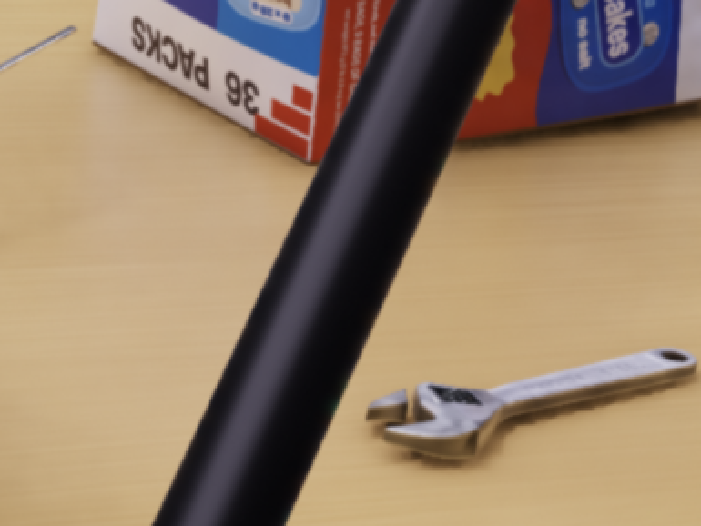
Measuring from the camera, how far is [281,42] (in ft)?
4.331

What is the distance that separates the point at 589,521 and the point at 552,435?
0.066m

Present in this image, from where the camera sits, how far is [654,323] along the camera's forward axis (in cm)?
121.1

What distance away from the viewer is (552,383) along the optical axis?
3.694 ft

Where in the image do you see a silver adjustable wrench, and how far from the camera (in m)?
(476,419), 1.078 m

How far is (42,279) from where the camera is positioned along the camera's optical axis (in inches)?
46.33

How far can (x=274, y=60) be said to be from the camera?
132.6 cm

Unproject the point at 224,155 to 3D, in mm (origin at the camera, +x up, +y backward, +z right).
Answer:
(43, -1328, -50)

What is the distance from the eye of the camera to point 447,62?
1.721ft

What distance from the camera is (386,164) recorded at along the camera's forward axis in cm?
51.4

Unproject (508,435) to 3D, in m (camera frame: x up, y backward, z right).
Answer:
(-0.057, -1.096, 0.052)

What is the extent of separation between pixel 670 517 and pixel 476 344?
0.466ft

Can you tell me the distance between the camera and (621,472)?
107.9 centimetres

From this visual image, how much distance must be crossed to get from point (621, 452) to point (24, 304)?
215mm

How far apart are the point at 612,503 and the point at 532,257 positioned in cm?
22.1
